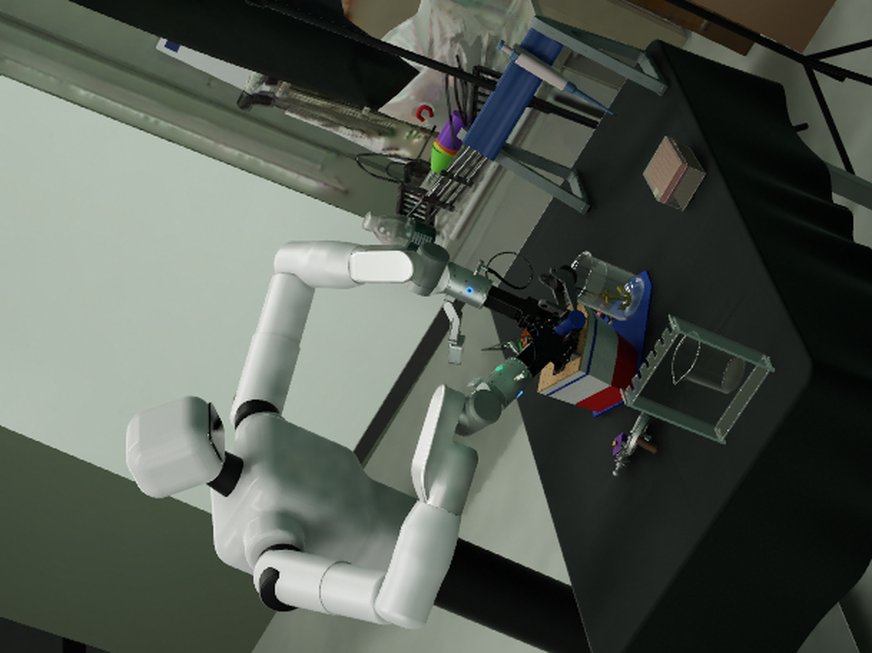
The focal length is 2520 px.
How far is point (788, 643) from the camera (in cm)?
403.6
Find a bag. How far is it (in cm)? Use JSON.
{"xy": [497, 7], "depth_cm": 575.6}
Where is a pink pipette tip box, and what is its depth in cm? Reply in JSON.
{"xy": [665, 169], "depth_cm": 437.4}
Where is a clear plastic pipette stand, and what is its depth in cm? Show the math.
Position in the image: (712, 337)
Edge pixels: (677, 426), (716, 333)
Size in the image = sqrt((716 - 677)**2 + (426 - 333)**2) = 101 px
True size ~ 16.1 cm
Distance = focal length * true size / size in the image = 2520 * 16.1 / 101 = 401.7 cm
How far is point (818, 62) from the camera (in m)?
5.186
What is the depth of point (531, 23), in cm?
458.0
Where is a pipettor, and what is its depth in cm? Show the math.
Position in the image: (546, 72)
Edge pixels: (499, 42), (597, 107)
Size in the image = sqrt((597 - 499)**2 + (107 - 42)**2) = 118 px
True size ~ 21.5 cm
Distance = focal length * true size / size in the image = 2520 * 21.5 / 118 = 459.2 cm
